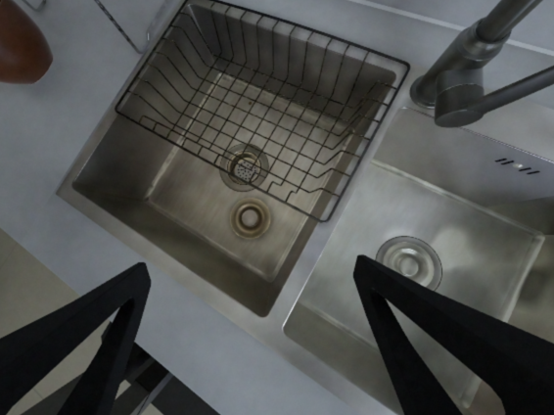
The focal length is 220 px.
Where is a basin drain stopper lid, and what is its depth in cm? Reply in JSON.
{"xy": [254, 213], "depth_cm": 46.4}
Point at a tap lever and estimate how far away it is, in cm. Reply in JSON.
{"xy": [472, 99], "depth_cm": 22.2}
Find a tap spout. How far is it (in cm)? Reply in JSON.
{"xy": [504, 15], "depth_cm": 18.4}
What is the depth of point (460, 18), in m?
0.30
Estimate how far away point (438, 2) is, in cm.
29.5
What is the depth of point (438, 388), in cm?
7.4
